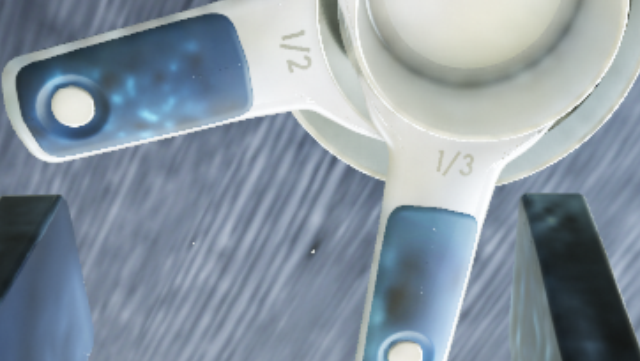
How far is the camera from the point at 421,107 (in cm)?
21.7

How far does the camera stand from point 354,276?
288 millimetres

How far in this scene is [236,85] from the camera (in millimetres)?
204

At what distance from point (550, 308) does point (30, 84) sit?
0.474ft

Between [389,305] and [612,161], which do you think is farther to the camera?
[612,161]

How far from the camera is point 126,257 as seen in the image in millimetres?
286

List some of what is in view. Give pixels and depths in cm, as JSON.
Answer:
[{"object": "metal measuring cup", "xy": [292, 41], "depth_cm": 20.3}]

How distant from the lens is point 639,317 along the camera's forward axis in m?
0.292

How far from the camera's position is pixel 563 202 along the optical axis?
98 mm

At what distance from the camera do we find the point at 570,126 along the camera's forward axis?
0.219 metres

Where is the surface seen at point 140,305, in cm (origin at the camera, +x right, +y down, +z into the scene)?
(-5.7, 4.0, 29.5)

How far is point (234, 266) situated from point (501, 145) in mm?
106

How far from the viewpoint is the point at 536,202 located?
98 millimetres

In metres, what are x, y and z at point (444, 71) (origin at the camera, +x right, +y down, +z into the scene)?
(0.031, -0.027, 0.230)

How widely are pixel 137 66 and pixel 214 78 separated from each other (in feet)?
0.054

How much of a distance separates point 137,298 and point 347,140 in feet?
0.349

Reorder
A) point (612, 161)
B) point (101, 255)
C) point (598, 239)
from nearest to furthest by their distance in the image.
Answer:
1. point (598, 239)
2. point (612, 161)
3. point (101, 255)

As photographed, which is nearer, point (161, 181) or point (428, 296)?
point (428, 296)
